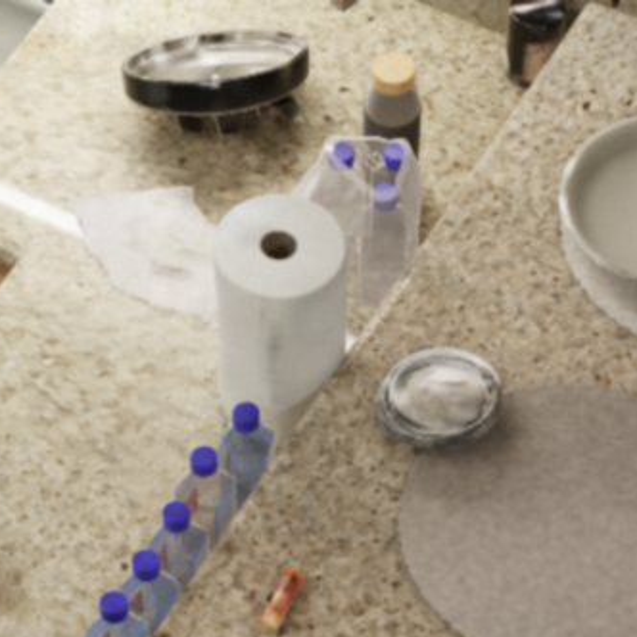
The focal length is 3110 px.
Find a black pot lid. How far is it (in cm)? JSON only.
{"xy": [188, 70], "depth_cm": 398.3}
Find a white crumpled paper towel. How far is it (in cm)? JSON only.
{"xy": [167, 265], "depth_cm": 382.9}
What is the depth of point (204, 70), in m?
3.98
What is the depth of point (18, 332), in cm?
379.2
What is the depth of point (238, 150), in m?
3.93
